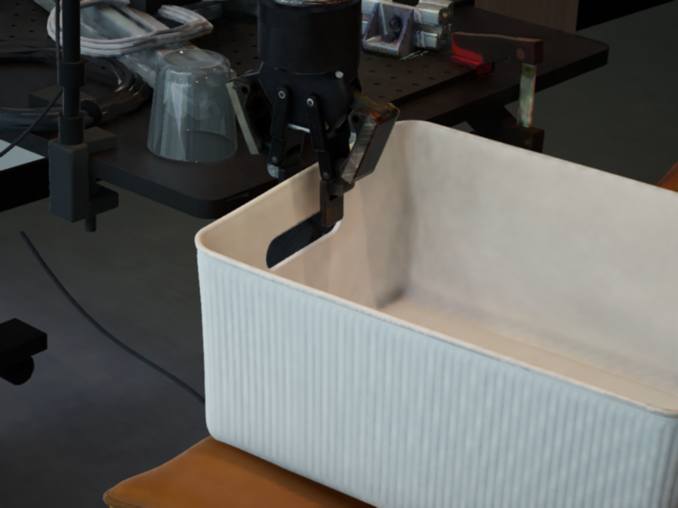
What's the camera depth reading for the spot at pixel <628, 462>? No need to be exact. Don't use digits. one hundred eleven centimetres
Could you estimate how far the spot at pixel <271, 170> is from the camera? No need to be exact. Don't use digits. one hundred thirty-eight centimetres
Does the camera see the spot at pixel <488, 161> from a shorter distance than the spot at pixel <495, 414>? Answer yes or no. no
Can you estimate how far the grey cable coil @ <204, 26> is from the spot at pixel <271, 170>? No need to be exact. Don't use digits. thirty-three centimetres
If you measured straight from the clear cylindrical container @ <182, 116> to the spot at pixel <488, 161> with a ruler, what would you get? No need to be exact. Don't use digits. twenty-six centimetres
From the spot at pixel <495, 414>, how far is the spot at pixel <628, 462>? No need to be exact. Don't use digits. nine centimetres
